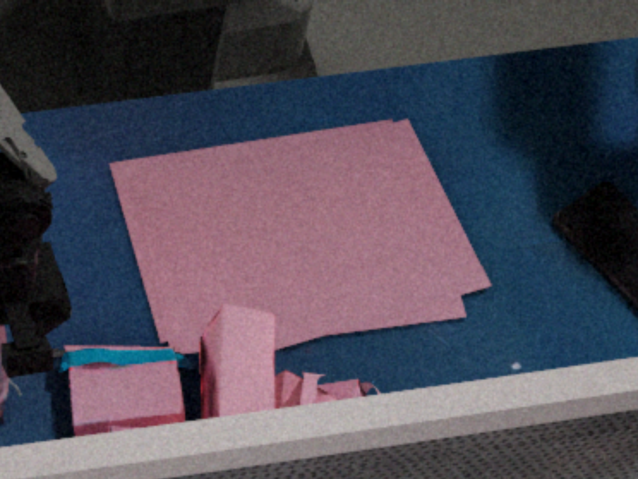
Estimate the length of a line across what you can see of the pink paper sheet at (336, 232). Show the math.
Actual size: about 29.0 cm
Edges: (178, 280), (448, 200)
Size in the image = sqrt((448 - 178)^2 + (280 - 200)^2) = 282 px
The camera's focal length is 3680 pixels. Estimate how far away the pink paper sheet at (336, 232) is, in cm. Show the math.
Depth = focal length * actual size / size in the image = 3680 * 29.0 / 282 = 378.4 cm
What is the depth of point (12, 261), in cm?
326.5
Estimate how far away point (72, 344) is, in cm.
353.2
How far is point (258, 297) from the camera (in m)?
3.57
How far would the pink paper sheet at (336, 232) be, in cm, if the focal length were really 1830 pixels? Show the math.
Depth = focal length * actual size / size in the image = 1830 * 29.0 / 282 = 188.2 cm
